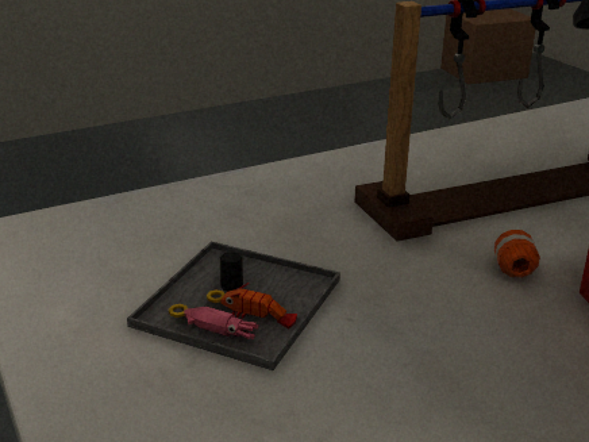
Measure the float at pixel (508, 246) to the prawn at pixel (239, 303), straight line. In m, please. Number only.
0.224
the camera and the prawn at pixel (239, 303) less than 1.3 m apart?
Yes.
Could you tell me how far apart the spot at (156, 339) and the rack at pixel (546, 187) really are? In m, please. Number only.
0.438
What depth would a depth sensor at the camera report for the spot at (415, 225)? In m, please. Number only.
0.705
